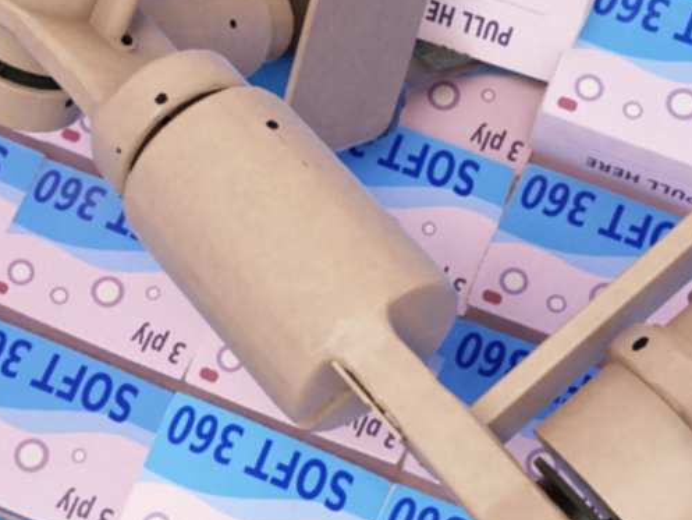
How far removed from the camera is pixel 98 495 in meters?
0.81

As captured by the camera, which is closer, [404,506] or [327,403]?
[327,403]

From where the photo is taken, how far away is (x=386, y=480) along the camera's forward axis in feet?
2.65

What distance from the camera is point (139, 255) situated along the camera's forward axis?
0.85m

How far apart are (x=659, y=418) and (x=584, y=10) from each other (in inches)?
16.91

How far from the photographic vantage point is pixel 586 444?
1.393ft

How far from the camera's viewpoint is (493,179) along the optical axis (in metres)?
0.86

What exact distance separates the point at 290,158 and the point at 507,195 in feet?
1.26

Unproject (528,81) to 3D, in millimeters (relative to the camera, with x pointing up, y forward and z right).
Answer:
(98, 876, 100)

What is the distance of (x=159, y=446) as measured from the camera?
0.81 m

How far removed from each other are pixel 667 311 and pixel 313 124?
23.2cm

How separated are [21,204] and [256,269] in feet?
1.38

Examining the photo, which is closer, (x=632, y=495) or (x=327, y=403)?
(x=632, y=495)

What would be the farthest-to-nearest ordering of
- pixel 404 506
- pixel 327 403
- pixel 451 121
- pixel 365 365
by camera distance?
pixel 451 121, pixel 404 506, pixel 327 403, pixel 365 365

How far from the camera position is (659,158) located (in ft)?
2.65

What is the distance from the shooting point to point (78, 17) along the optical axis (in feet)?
1.77

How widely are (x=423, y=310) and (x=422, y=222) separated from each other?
1.236 feet

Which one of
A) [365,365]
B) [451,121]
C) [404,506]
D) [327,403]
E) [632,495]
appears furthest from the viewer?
[451,121]

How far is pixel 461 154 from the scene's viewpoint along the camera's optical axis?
33.87 inches

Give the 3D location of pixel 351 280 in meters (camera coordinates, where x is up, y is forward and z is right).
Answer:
(-0.006, 0.458, 0.002)

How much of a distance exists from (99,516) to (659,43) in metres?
0.38

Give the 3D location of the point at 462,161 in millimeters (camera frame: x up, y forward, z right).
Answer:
(53, 859, 63)

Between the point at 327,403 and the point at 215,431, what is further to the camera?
the point at 215,431
